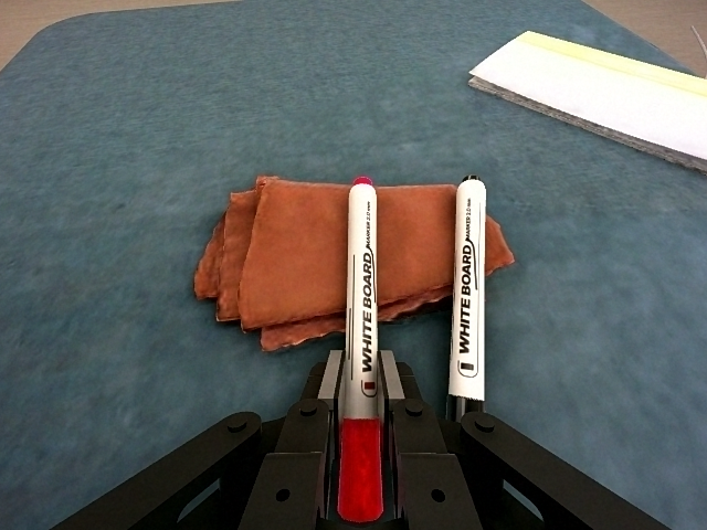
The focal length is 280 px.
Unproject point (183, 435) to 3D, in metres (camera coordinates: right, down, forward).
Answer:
(-0.074, 0.075, 0.126)

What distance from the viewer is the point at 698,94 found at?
0.24 metres

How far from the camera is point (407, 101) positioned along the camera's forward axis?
0.26 m

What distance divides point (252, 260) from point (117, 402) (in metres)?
0.09

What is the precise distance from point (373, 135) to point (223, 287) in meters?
0.17

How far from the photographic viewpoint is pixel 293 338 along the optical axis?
14.0 cm

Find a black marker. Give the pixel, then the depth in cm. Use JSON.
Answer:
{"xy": [461, 343], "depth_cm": 12.3}

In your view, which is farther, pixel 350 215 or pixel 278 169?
pixel 278 169

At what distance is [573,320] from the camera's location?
0.15 m

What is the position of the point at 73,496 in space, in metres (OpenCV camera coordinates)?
(-0.112, 0.093, 0.117)

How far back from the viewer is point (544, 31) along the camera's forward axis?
327 millimetres

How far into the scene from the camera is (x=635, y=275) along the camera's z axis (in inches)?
6.24

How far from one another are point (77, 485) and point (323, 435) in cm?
12.3

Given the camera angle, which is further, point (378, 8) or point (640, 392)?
point (378, 8)

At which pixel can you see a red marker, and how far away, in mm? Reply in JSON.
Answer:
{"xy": [365, 289], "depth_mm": 128}

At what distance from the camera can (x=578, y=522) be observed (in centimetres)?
5.1

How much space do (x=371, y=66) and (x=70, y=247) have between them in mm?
297

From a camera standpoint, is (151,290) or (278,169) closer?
(151,290)

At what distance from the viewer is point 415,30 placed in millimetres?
334
